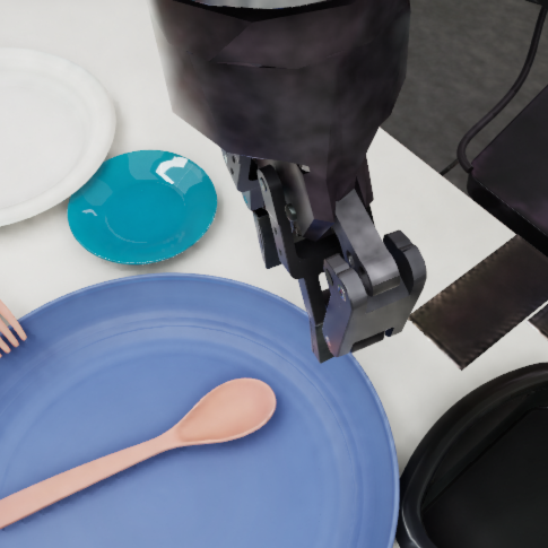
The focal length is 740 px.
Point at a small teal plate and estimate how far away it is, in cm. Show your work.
Position in the image: (128, 229)
Edges: (68, 207), (216, 207)
Size in pixels = 216 - 68 = 148 px
Actual size ≈ 9.9 cm
Depth = focal length * actual size / size in pixels = 740 * 9.9 / 148 = 49.5 cm
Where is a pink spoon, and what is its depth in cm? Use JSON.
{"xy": [233, 407], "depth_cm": 41.9}
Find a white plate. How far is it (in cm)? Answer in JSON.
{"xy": [29, 136], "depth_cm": 53.8}
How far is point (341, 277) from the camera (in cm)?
22.0
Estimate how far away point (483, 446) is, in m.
0.422
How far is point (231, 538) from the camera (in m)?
0.387
